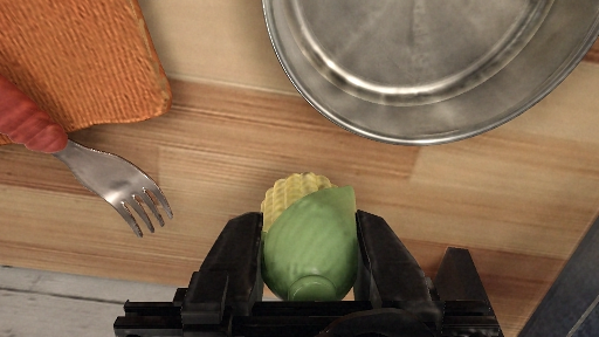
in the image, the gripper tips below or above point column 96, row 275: above
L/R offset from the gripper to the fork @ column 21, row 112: 9.6 cm to the left
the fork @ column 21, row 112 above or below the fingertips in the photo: above
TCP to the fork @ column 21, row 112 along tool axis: 1.0 cm
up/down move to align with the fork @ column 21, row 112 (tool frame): 4.2 cm up
